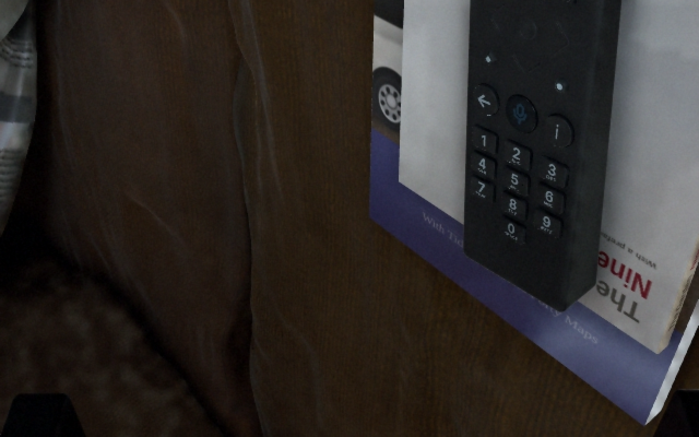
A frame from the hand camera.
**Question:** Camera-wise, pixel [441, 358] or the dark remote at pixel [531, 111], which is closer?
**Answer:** The closer one is the dark remote at pixel [531, 111].

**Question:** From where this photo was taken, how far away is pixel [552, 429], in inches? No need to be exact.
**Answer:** It's 15 in away.

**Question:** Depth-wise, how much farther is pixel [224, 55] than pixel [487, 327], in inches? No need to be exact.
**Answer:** By about 5 in.

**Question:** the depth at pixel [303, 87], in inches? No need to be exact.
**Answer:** The depth is 16 in.

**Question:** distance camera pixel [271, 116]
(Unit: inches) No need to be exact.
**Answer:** Maybe 18 in.

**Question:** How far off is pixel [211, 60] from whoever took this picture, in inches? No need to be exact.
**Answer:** The camera is 20 in from pixel [211, 60].

